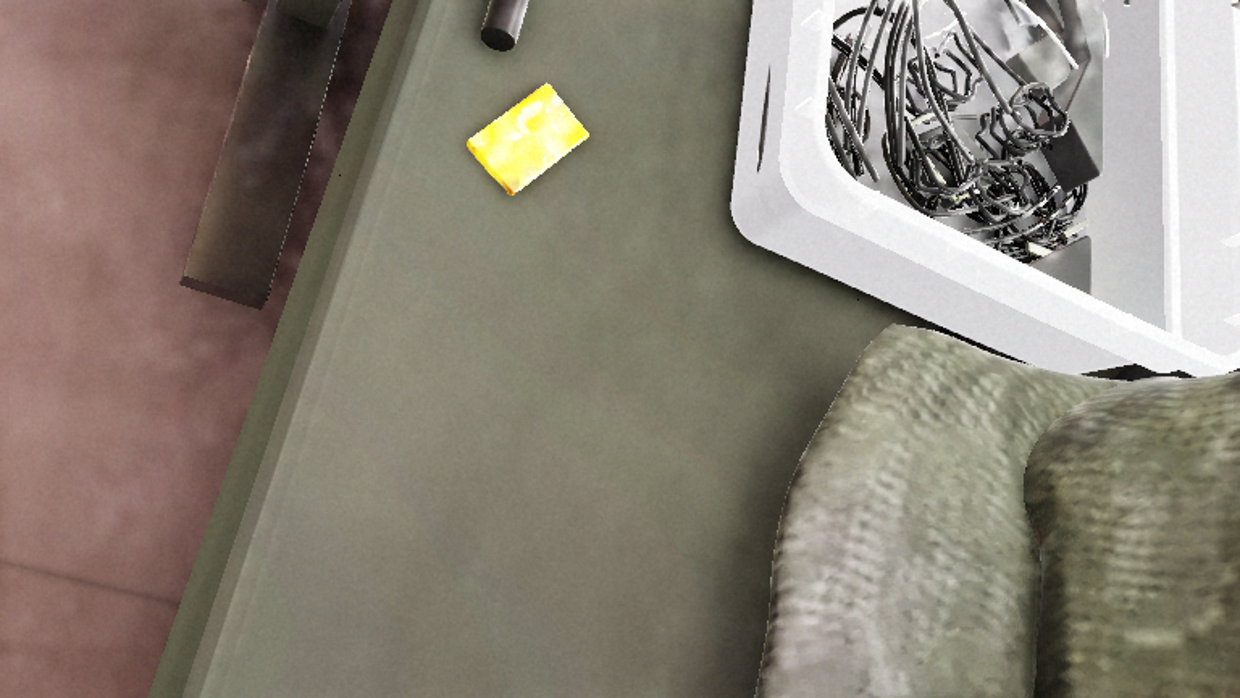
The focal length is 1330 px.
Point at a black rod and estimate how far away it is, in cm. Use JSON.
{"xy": [506, 21], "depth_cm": 88.6}
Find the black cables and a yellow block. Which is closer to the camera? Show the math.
Black cables: at (1076, 50), depth: about 113.7 cm
Yellow block: at (517, 136), depth: about 88.4 cm
Comparison: 88.4 < 113.7
Closer to the camera: yellow block
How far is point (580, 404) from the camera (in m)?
0.85
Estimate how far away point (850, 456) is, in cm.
81.6
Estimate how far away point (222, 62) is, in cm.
128.9
